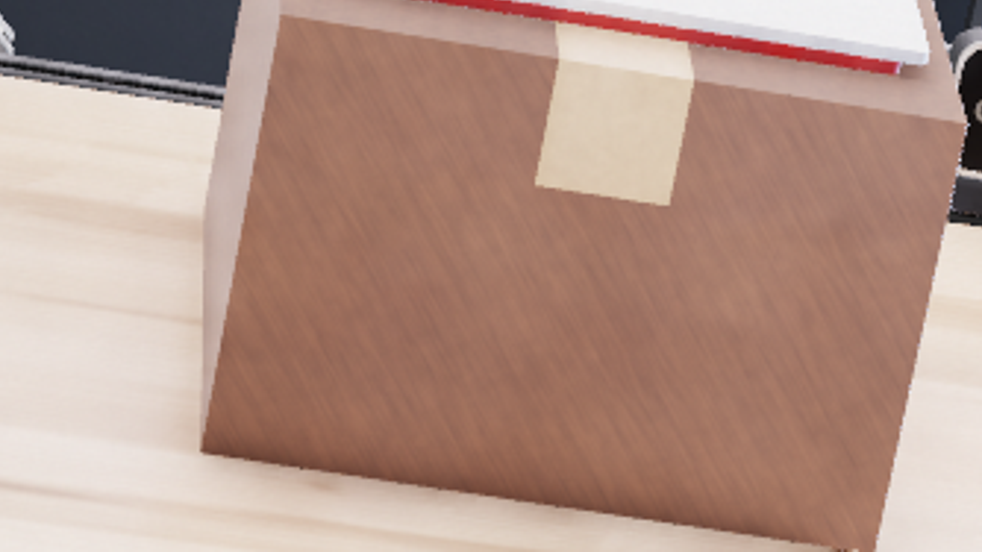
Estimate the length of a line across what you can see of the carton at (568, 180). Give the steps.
Actual size ≈ 20.6 cm
Endpoints: (220, 124), (943, 242)
Size in pixels = √((943 − 220)² + (242 − 124)²) = 733 px
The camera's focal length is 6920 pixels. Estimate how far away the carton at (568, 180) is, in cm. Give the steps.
Distance = focal length × actual size ÷ size in pixels = 6920 × 20.6 ÷ 733 = 194.5 cm
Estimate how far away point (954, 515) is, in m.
1.908
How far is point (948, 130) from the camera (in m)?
1.831
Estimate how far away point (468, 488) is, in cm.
185.2
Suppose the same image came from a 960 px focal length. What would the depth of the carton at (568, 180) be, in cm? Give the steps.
Distance = focal length × actual size ÷ size in pixels = 960 × 20.6 ÷ 733 = 27.0 cm
